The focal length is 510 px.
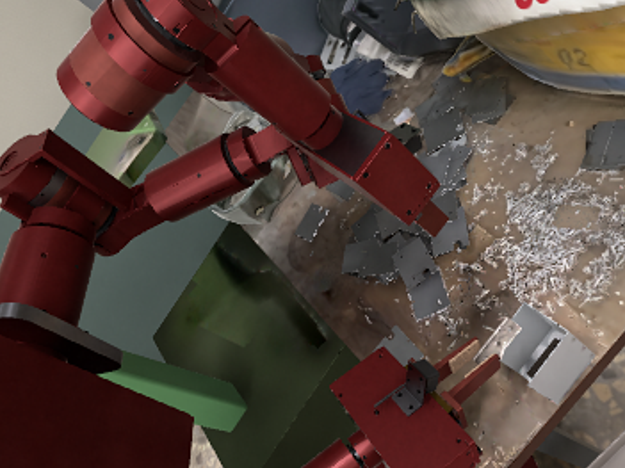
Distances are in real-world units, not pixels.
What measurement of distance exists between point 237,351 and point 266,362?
5.45 inches

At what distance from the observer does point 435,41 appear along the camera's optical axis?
0.98m

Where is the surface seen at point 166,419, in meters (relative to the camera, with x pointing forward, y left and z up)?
(0.608, 0.175, -0.223)

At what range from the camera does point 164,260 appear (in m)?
2.27

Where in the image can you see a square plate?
[431,136]

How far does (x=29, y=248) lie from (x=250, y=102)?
35.6 centimetres

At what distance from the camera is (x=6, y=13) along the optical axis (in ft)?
5.50

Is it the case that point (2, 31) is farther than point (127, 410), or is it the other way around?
point (2, 31)

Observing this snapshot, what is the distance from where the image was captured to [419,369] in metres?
0.47

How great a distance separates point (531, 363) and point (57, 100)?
1.81 meters

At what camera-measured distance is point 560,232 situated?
0.69 m

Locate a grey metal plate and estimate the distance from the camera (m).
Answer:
(440, 241), 0.801 m

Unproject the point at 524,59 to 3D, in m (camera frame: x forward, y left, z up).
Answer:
(0.735, -0.310, 0.255)

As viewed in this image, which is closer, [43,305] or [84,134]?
[43,305]

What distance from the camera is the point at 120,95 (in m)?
0.33

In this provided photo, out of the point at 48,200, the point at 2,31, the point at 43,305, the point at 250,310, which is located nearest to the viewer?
the point at 43,305

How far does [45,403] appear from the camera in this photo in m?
0.46

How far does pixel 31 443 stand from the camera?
1.445 ft

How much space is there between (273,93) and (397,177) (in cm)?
10.8
